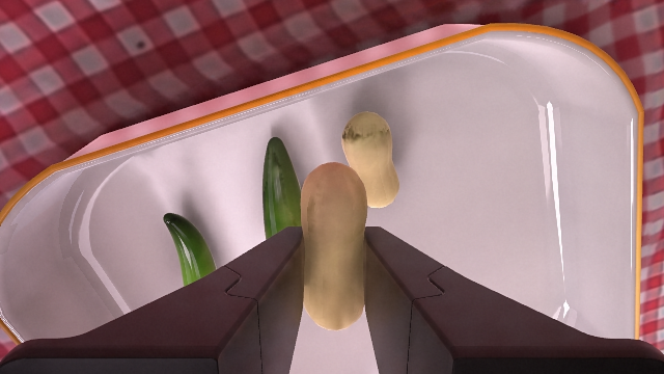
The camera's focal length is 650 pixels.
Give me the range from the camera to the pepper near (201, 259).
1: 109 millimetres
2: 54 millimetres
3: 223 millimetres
3
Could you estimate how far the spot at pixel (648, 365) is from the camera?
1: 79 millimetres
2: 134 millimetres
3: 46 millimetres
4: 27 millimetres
1
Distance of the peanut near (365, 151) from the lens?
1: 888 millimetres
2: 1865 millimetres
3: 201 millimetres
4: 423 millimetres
3
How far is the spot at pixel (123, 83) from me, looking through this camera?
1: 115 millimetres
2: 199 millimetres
2
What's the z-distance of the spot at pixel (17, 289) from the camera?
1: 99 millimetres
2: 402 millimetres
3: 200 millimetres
3
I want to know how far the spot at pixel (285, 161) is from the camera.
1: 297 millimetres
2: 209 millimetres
2
